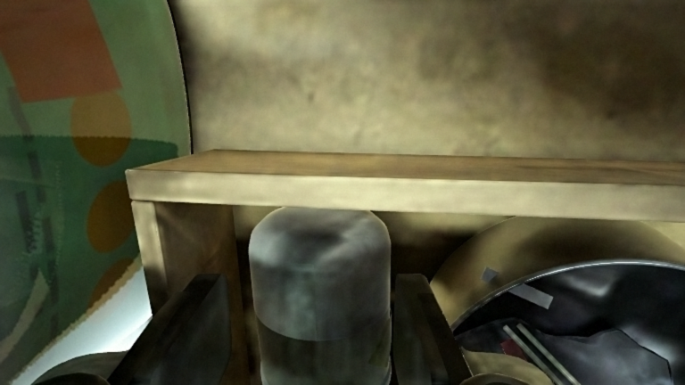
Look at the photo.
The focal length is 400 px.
In the plane perpendicular to the gripper's axis, the tool must move to align with the spot at 119,206 by 4.7 centimeters left and 2.3 centimeters up.
Looking down the gripper's axis, the fingertips are behind the spot at 574,60 by 2.1 centimeters.
Relative to where the jaws point in the wrist view, the spot at 208,77 is 5.5 centimeters up.
Measured along the approach axis, the fingertips are short of the spot at 208,77 by 3.7 centimeters.
Aligning the TCP with the spot at 208,77 requires a shift to the left.
